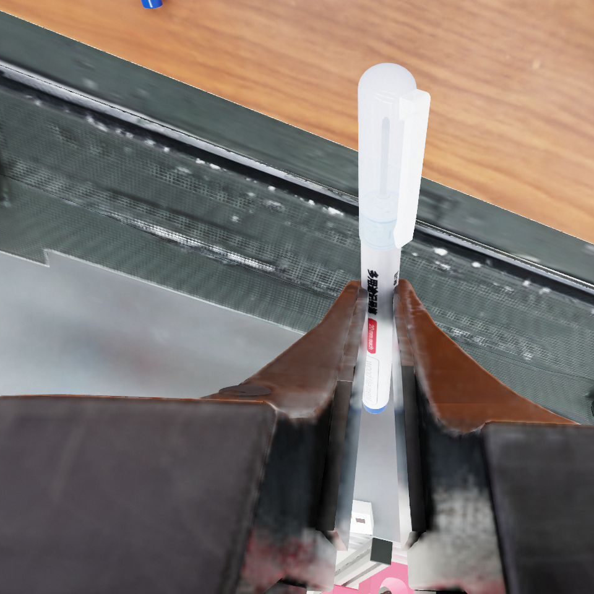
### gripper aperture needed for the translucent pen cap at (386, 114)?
14 millimetres

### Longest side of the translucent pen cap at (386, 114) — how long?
42 millimetres

